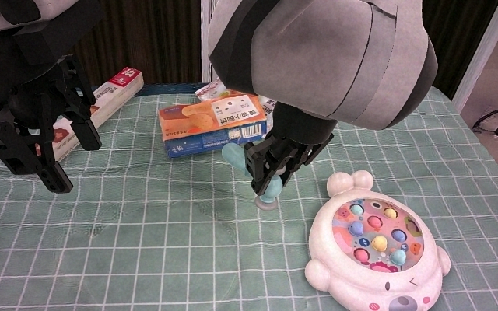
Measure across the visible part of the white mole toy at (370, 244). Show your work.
Real size ≈ 22.0 cm
Edges: (312, 224), (448, 272)
Size in the image = √((448 - 312)² + (272 - 224)²) = 144 px
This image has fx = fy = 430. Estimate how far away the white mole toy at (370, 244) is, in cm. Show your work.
Distance = focal length · real size / size in the image = 430 · 22.0 / 144 = 65.7 cm
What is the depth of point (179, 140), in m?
0.812
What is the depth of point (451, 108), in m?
1.013
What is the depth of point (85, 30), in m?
0.374
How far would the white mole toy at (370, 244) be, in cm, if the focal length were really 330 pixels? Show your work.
Distance = focal length · real size / size in the image = 330 · 22.0 / 144 = 50.4 cm
